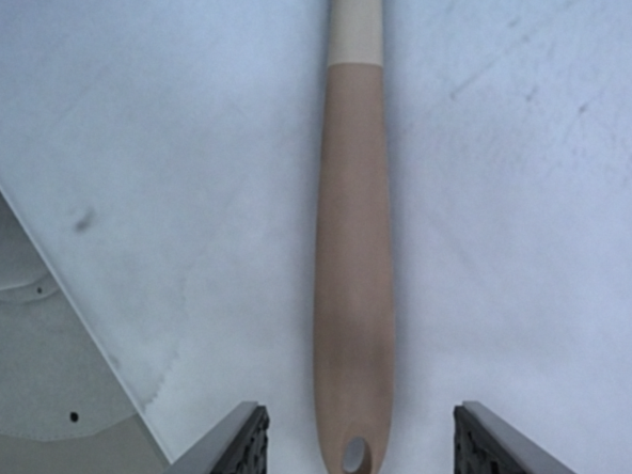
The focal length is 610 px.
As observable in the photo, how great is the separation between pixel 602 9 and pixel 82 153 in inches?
6.48

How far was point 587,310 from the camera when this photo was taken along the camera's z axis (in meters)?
0.158

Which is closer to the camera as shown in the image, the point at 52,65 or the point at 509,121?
the point at 509,121

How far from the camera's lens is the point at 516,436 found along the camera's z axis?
0.109 m

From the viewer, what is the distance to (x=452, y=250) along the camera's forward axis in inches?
6.67

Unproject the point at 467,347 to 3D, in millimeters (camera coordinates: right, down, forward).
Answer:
(43, 31, 170)

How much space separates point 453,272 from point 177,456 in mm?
111

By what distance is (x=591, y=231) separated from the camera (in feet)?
0.514

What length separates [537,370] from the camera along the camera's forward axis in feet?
0.538

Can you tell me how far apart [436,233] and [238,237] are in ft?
0.202

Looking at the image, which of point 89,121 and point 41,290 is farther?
point 41,290

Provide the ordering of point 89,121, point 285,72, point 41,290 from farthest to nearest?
point 41,290 > point 89,121 > point 285,72

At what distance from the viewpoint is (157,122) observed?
0.199m

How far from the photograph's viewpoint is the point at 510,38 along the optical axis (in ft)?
0.526

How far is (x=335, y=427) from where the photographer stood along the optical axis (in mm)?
162

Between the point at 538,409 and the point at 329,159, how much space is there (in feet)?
0.292

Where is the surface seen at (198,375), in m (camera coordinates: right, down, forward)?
(-0.038, 0.045, 0.200)

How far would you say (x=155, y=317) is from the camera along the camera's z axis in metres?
0.204

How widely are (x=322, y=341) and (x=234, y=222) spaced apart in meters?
0.051

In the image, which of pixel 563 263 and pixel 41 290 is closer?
pixel 563 263

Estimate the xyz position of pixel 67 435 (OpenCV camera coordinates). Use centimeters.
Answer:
(-27.1, 21.7, 68.3)

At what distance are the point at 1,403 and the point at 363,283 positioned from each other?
26.99 inches

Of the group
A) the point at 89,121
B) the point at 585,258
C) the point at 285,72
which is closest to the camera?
the point at 585,258
